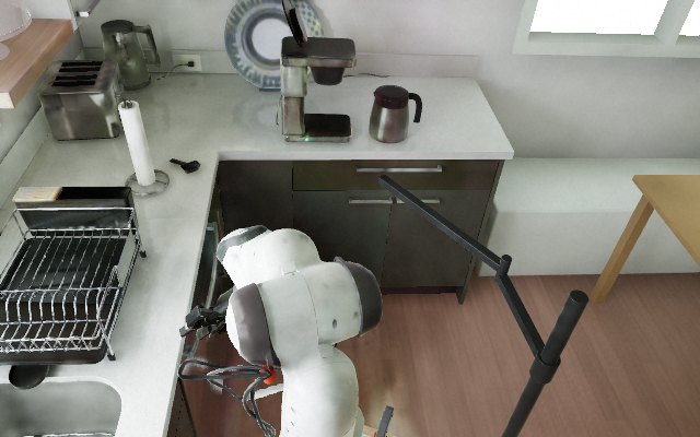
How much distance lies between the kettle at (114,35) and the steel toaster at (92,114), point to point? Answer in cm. The segment joining the kettle at (114,35) and the steel toaster at (92,114) has a length of 41 centimetres.
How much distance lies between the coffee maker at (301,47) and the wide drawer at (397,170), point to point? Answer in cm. The segment joining the coffee maker at (301,47) and the wide drawer at (397,170) has a length of 58 centimetres.
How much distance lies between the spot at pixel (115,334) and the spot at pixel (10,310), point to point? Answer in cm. The segment joining the spot at pixel (115,334) and the spot at pixel (10,310) has a length of 25 centimetres.
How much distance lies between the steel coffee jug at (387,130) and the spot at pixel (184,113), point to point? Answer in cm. The segment joining the steel coffee jug at (387,130) and the spot at pixel (184,113) has a length of 82 centimetres.
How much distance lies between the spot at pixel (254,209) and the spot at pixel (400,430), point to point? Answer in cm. The segment joining the spot at pixel (254,209) and the spot at pixel (400,430) has a length of 107 centimetres.
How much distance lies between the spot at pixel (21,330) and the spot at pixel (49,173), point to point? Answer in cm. The segment joining the spot at pixel (21,330) and the spot at pixel (49,173) has a length of 73 centimetres.
